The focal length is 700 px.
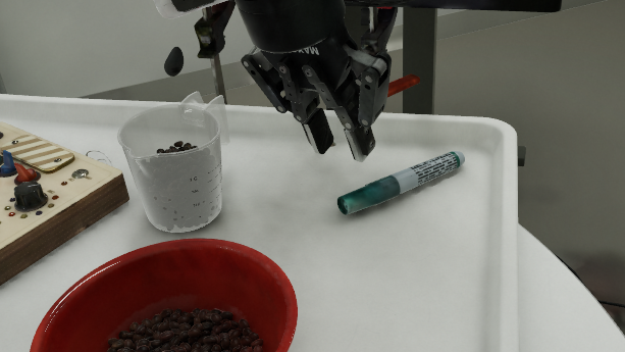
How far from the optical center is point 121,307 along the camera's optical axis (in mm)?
486

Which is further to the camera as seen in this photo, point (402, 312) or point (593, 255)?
point (593, 255)

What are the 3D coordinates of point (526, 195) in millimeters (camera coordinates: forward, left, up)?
(1855, -569, -52)

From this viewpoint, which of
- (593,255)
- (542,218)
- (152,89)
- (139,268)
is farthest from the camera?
(152,89)

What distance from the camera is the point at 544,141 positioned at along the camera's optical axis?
2.077 meters

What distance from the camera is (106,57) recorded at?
7.498 ft

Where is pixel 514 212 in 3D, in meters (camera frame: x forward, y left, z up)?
(0.547, -0.158, -0.029)

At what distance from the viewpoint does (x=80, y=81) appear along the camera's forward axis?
2.290m

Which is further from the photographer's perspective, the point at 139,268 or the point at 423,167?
the point at 423,167

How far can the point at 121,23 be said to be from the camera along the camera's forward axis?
7.385 feet

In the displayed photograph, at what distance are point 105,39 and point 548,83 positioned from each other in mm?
1490

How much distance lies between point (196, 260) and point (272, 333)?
0.078 metres

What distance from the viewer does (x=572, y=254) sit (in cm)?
164.6

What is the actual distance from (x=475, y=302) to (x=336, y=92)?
19.1 cm

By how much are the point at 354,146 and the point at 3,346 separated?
1.001ft

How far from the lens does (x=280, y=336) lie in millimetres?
443

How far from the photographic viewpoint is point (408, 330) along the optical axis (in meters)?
0.487

